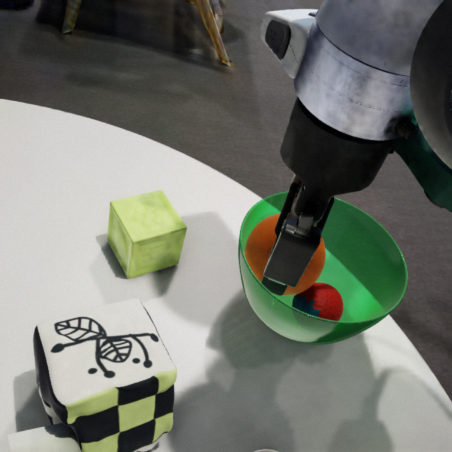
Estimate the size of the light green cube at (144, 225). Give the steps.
Physical size: about 7.5 cm
Endpoints: (135, 195), (158, 270)
Apparent size = sqrt((158 - 135)^2 + (270 - 195)^2) = 78 px
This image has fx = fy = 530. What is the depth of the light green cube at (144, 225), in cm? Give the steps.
Depth = focal length * physical size / apparent size = 530 * 7.5 / 78 = 51.0 cm
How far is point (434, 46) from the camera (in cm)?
20.7
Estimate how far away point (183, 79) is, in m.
2.176
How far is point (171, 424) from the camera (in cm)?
37.2
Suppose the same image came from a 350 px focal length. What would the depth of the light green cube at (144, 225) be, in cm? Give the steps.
Depth = focal length * physical size / apparent size = 350 * 7.5 / 78 = 33.7 cm
